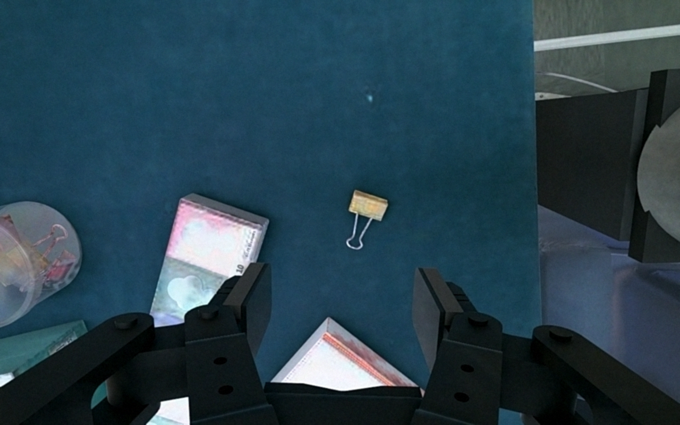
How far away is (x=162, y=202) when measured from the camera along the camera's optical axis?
406 mm

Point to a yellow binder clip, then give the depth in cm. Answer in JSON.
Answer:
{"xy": [362, 206], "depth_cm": 39.2}

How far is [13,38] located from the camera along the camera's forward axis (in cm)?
37.7

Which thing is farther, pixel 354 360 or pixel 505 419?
pixel 505 419

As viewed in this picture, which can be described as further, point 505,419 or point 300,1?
point 505,419

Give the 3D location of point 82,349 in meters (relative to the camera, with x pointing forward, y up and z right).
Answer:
(0.091, -0.029, -0.055)

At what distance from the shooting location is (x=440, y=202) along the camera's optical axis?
40.0cm

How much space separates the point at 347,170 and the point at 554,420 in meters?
0.311

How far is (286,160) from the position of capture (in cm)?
39.5

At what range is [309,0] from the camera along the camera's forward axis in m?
0.364

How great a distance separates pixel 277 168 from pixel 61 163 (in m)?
0.205

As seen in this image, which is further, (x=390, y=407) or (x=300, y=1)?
(x=300, y=1)

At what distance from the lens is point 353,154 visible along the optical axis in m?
0.392

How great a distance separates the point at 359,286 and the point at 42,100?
343 millimetres

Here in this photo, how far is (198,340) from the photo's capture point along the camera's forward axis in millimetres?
86

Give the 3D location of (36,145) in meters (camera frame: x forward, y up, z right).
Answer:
(0.397, 0.063, -0.286)

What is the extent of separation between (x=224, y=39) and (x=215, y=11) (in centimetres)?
2.4

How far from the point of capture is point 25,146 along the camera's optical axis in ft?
1.305
